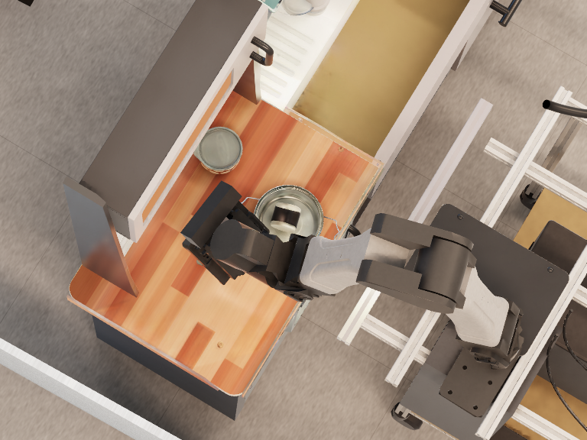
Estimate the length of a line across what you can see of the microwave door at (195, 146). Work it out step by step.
Actual size ~ 30.9 cm
Opposite edges: (135, 242), (265, 35)
Size in pixels = sqrt((265 - 135)**2 + (242 - 35)**2) = 244 px
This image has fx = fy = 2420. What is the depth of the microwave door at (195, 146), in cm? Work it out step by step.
Distance from the camera = focal length * actual size / size in pixels = 2420 * 30.9 / 244 = 306.5 cm
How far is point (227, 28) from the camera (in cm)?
299.3
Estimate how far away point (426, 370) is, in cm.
336.9
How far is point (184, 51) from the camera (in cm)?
298.7
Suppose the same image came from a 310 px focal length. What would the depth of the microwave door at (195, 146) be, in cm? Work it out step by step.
Distance from the camera = focal length * actual size / size in pixels = 310 * 30.9 / 244 = 39.3 cm
